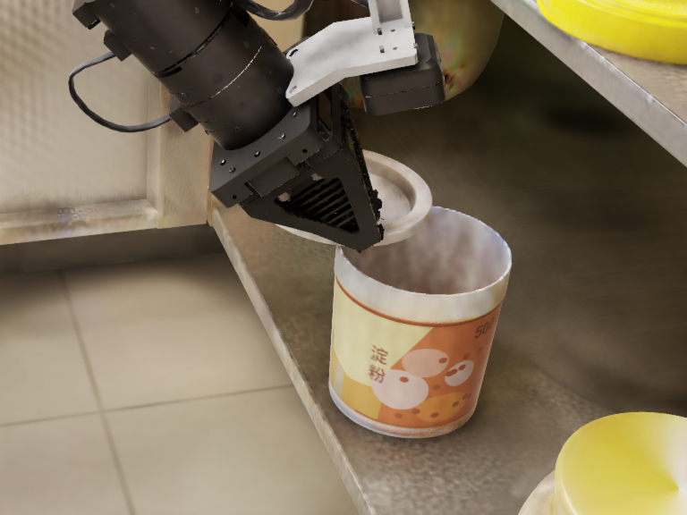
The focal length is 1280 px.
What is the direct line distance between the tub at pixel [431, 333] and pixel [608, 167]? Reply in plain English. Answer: Estimated: 470mm.
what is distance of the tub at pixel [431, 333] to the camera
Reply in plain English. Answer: The camera is 779mm from the tub at pixel [431, 333].
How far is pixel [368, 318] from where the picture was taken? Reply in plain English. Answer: That's 787mm.
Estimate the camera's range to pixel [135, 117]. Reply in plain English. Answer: Somewhere near 1002mm.
